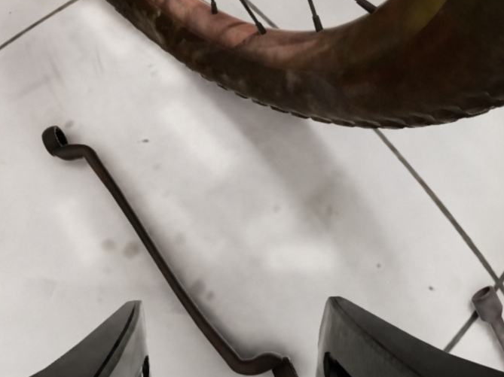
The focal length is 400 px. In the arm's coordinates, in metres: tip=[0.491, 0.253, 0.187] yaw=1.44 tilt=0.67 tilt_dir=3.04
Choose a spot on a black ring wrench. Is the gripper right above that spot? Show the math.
Black ring wrench: pixel (55, 144)
Spot straight below the gripper: (215, 306)
Offset right in the picture ≈ -0.105 m
Offset up in the picture ≈ 0.100 m
Picture right, in the arm's axes = (cos(yaw), sin(yaw)) = (cos(1.44), sin(1.44)) = (0.130, 0.991)
Picture up, in the arm's axes = (-sin(yaw), cos(yaw)) = (-0.991, 0.130)
Move = offset right × picture right + offset up × picture up = -0.105 × (0.130, 0.991) + 0.100 × (-0.991, 0.130) = (-0.113, -0.091) m
Goal = tip + move = (0.491, 0.253) + (-0.113, -0.091) = (0.378, 0.162) m
Distance to move = √((-0.113)² + (-0.091)²) = 0.145 m
Lined up (within 0.02 m)? 0.145 ≥ 0.02, so no
